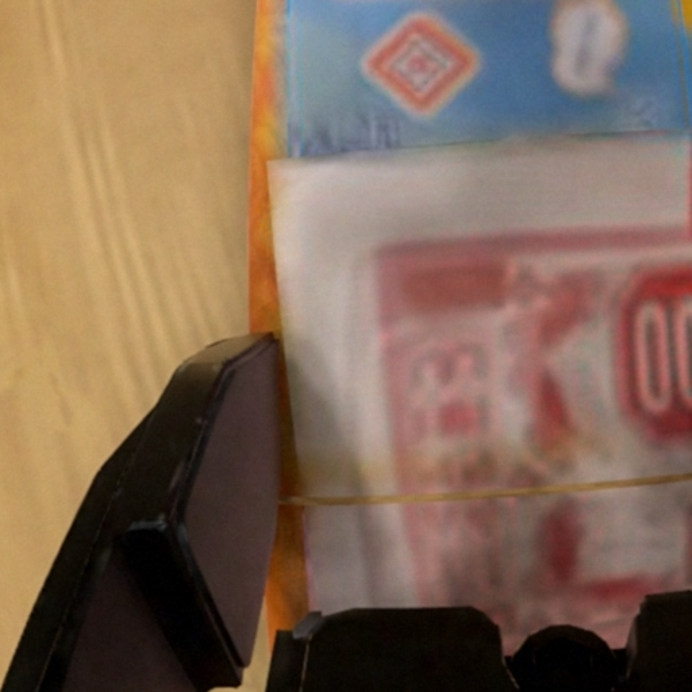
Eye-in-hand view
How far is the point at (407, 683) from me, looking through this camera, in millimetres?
29
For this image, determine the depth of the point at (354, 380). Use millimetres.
100
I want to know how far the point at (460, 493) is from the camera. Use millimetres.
99
